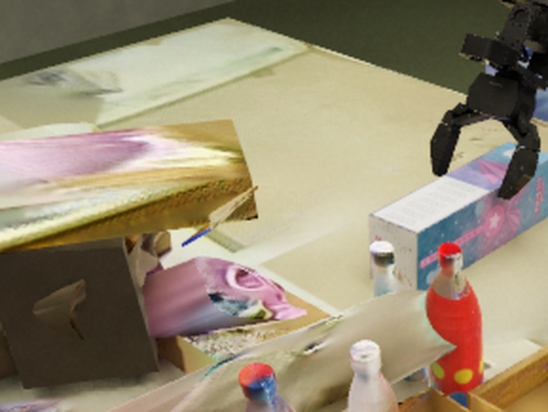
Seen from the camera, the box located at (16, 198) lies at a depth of 1084 mm.
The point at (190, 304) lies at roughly 1190 mm from the camera.
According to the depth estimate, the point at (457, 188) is 1390 mm from the camera.
